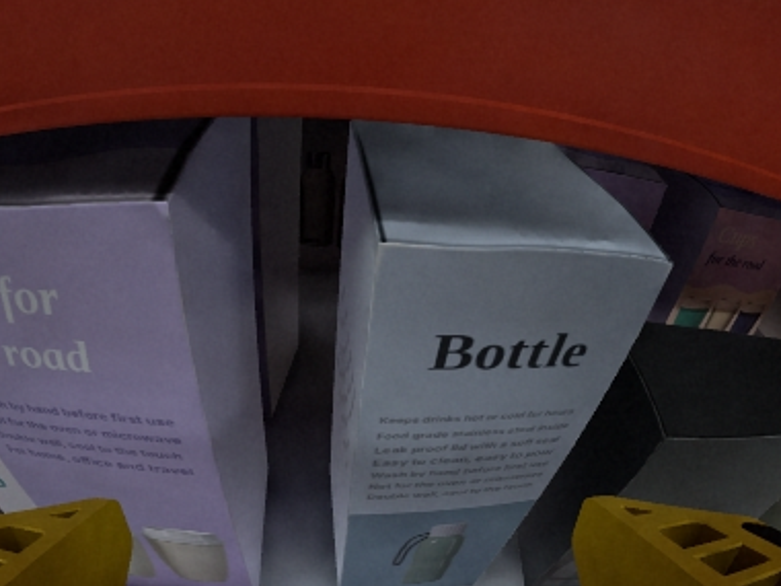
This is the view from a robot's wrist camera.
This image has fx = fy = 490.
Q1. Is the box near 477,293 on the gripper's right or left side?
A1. right

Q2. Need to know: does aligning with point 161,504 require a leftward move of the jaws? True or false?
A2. true

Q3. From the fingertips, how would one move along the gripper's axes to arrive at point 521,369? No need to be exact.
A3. 5 cm to the right / 0 cm up / 6 cm forward

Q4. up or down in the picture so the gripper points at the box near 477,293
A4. up

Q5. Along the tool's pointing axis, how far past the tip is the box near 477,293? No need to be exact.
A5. 5 cm

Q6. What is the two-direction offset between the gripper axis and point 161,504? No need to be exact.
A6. 8 cm to the left / 6 cm down

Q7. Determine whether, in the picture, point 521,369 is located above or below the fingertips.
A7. above

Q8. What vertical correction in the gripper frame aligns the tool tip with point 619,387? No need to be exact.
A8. 4 cm down

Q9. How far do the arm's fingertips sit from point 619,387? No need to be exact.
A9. 17 cm

